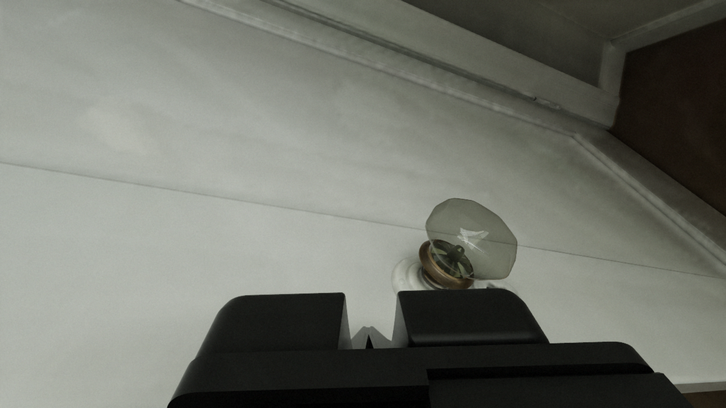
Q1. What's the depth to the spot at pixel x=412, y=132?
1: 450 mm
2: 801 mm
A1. 1

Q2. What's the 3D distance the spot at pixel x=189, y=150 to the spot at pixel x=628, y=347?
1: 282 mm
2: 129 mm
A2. 1

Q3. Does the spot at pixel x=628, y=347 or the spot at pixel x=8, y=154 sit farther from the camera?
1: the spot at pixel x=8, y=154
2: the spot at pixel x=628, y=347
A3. 1

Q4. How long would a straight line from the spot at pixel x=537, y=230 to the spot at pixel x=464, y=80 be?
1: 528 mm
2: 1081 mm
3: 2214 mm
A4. 1

